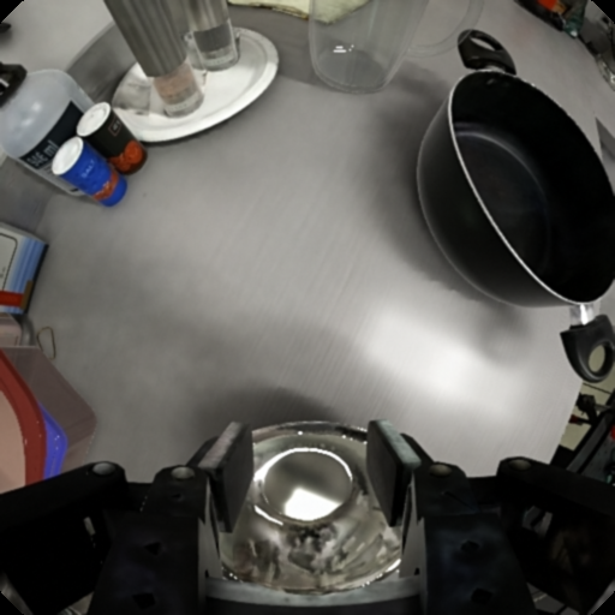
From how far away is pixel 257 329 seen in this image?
25.9 cm

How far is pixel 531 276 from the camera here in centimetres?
16.3

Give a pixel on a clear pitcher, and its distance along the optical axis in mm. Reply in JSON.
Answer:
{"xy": [365, 29], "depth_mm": 172}

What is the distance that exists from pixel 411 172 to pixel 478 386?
240 mm

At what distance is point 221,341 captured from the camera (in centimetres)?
25.7

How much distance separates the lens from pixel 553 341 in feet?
0.88

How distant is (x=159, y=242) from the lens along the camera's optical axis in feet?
0.86

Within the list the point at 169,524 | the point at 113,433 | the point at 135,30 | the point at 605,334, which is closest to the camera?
the point at 169,524

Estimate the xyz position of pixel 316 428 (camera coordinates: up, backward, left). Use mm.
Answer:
(-81, -181, -6)

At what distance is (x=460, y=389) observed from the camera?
10.27 inches

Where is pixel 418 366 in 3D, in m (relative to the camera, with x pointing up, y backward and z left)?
(-0.058, -0.261, -0.108)

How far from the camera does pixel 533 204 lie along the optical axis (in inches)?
10.86

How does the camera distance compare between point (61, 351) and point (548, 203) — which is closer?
point (61, 351)

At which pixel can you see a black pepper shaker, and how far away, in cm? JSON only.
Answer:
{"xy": [108, 143], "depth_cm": 20.1}

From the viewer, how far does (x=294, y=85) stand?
0.28m

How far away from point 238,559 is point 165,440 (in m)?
0.14

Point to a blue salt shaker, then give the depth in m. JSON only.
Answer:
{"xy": [69, 161], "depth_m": 0.173}

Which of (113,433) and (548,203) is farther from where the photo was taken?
(548,203)

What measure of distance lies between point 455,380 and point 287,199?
0.25 metres

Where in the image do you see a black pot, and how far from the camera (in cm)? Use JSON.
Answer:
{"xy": [500, 149], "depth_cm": 28.0}

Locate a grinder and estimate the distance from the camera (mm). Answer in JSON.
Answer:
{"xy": [177, 96], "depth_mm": 235}

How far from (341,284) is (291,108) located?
0.695 ft
